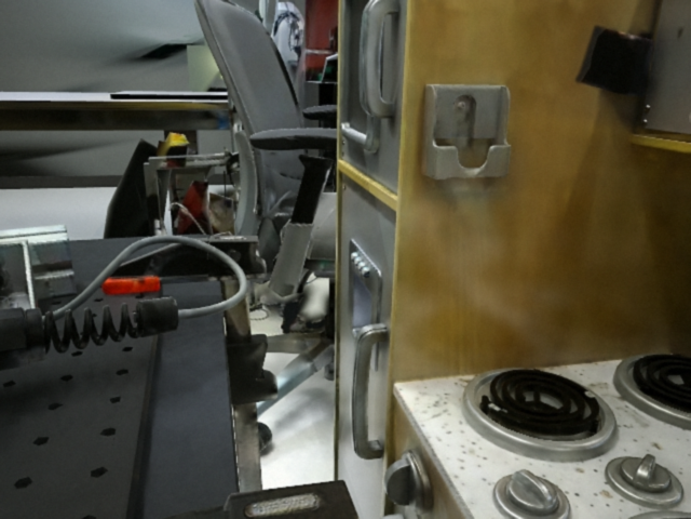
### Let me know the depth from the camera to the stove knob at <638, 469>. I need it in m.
0.418 m.

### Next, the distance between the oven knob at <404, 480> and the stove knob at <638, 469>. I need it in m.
0.188 m.

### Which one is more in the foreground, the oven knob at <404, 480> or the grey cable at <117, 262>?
The grey cable.

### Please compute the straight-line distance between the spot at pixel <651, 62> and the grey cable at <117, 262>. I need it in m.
0.492 m.

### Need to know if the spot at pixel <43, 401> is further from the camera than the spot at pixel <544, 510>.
No.

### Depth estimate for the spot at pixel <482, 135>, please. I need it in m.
0.497 m.

